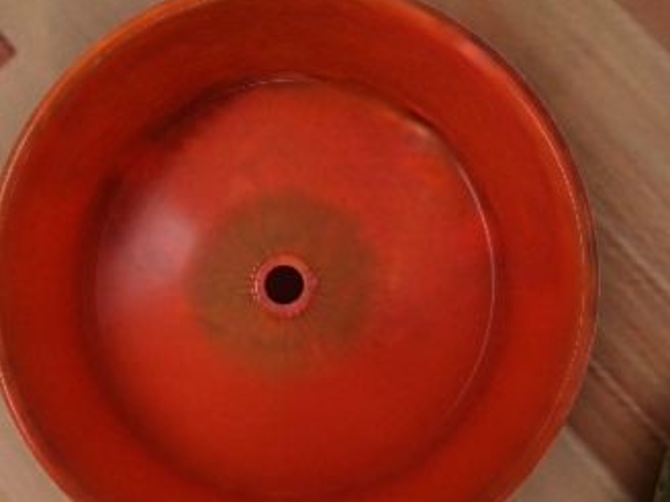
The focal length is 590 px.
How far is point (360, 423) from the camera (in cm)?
10.7
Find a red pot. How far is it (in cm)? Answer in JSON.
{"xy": [205, 323], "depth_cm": 11.1}
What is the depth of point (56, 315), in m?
0.105
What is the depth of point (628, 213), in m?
0.107
